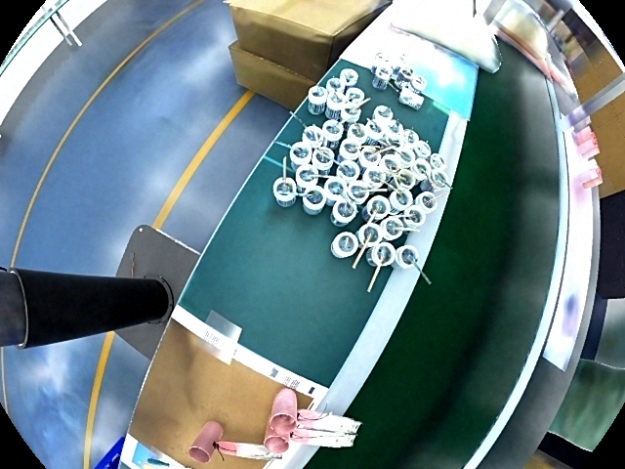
[request] Depth to point (x=329, y=198), please. Answer in a sentence.
[reply] I'd estimate 39.0 cm.
[request] Depth estimate for the brown cardboard box seen at (x=257, y=67), please. Tell me briefly.
[reply] About 113.7 cm.
[request] is the camera less than 200 cm away from point (x=267, y=106)
(Y/N)
[reply] Y.
[request] In the actual world, the brown cardboard box seen at (x=257, y=67) is how far from point (x=255, y=116)? Tell me briefly.
[reply] 30.7 cm or so.
[request] Distance of point (x=481, y=451) from the lens? Answer in a sentence.
[reply] Point (x=481, y=451) sits about 34.2 cm away.
